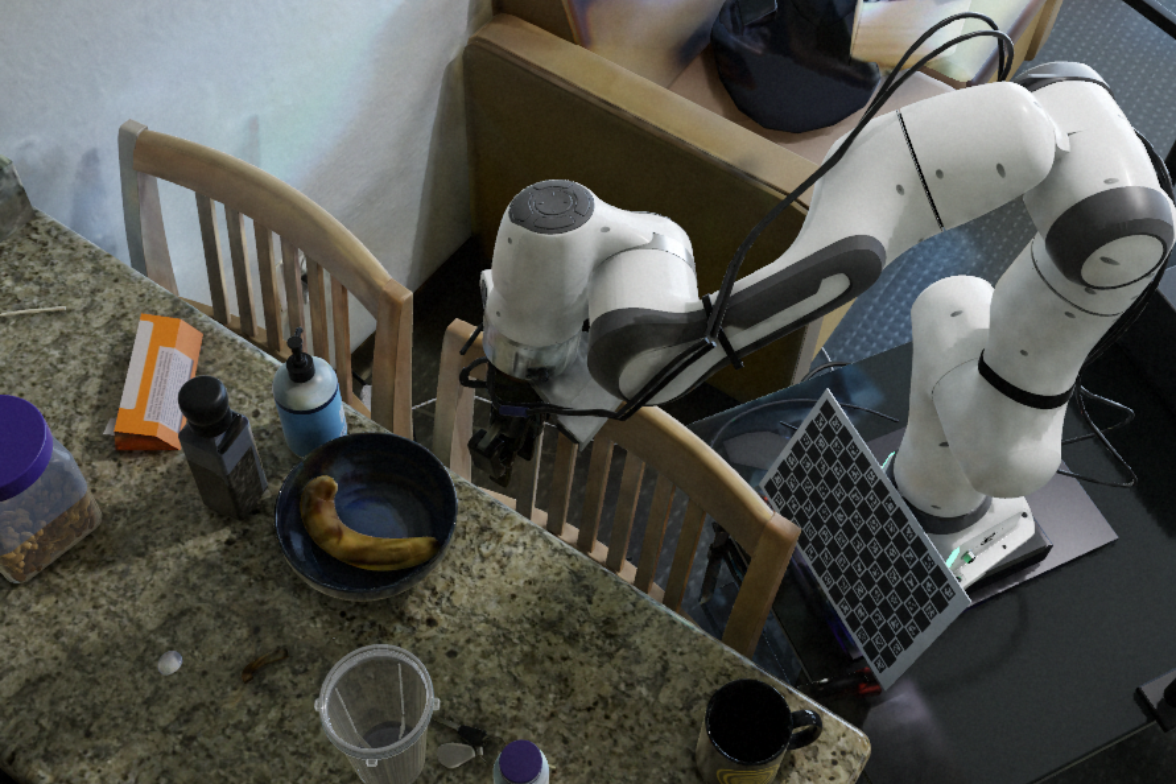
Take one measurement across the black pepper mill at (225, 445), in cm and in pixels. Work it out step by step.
Real span ≈ 7.0 cm
Edges: (186, 460), (253, 435)
Span in the image = √((253 - 186)² + (460 - 435)²) = 72 px
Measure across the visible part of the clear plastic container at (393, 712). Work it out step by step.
Real span ≈ 9.5 cm
Edges: (340, 749), (430, 678)
Span in the image = √((430 - 340)² + (749 - 678)²) = 115 px
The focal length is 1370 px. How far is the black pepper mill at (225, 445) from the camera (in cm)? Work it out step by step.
Distance = focal length × real span / span in the image = 1370 × 7.0 / 72 = 133.2 cm
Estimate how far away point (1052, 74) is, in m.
1.188
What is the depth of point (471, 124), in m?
2.551
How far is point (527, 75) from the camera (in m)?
2.359
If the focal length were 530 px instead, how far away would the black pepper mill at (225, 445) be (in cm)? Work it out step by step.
Distance = focal length × real span / span in the image = 530 × 7.0 / 72 = 51.5 cm
